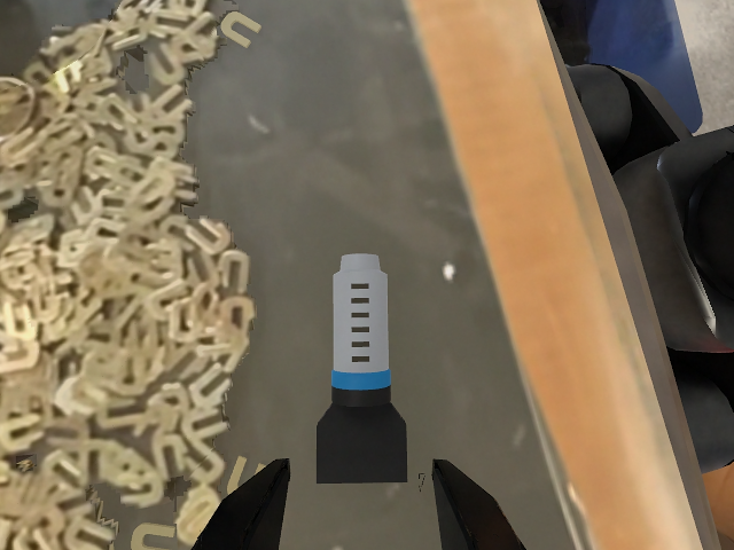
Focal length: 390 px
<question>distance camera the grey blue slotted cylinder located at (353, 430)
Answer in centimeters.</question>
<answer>9.8</answer>
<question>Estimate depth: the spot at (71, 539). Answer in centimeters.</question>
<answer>9.8</answer>
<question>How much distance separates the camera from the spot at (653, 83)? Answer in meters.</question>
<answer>0.682</answer>
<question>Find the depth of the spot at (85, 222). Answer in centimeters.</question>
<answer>10.3</answer>
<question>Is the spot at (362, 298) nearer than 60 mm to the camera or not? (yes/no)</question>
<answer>No.</answer>
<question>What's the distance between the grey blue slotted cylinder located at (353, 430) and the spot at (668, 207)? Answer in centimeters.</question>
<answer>23.3</answer>
